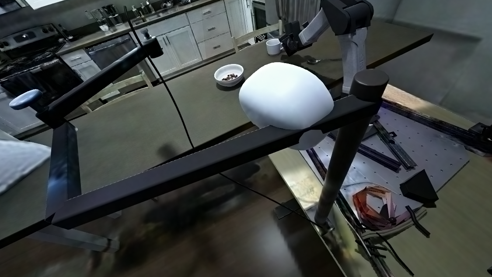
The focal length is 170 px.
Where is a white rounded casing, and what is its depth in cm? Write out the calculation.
Position in the image: (264, 96)
Opposite edges: (250, 120), (316, 76)
Apparent size = √((316 - 250)² + (120 - 76)²) = 79 px
Actual size ≈ 8.8 cm
Distance from the camera = focal length × actual size / apparent size = 170 × 8.8 / 79 = 18.9 cm
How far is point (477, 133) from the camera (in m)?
0.59
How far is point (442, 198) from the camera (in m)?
0.50
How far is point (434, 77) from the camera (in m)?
1.50
